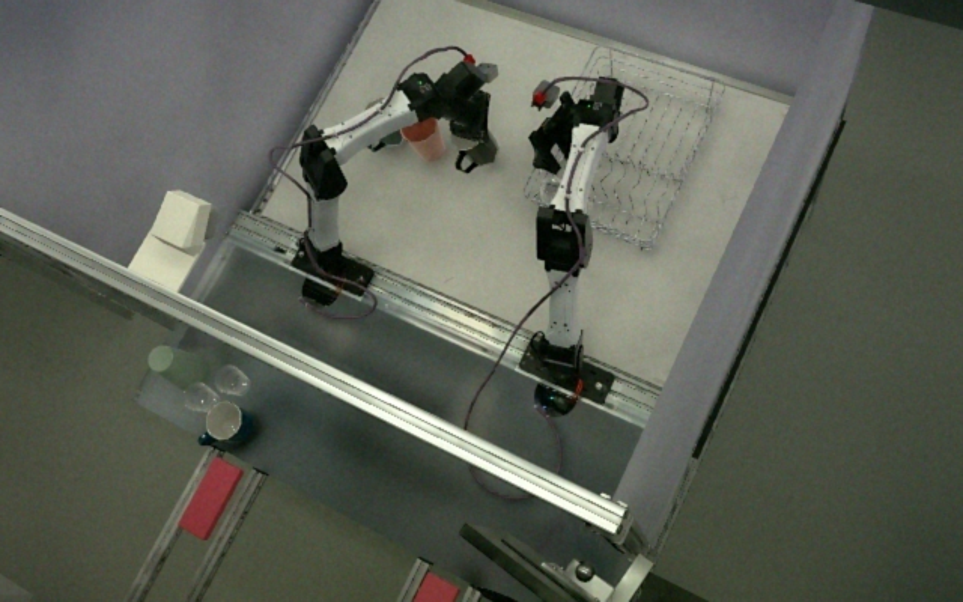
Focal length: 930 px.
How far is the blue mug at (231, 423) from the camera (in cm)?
198.1
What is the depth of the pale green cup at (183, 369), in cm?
220.7
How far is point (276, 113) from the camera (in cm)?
226.4
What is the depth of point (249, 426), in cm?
204.7
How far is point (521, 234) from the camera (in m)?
2.111
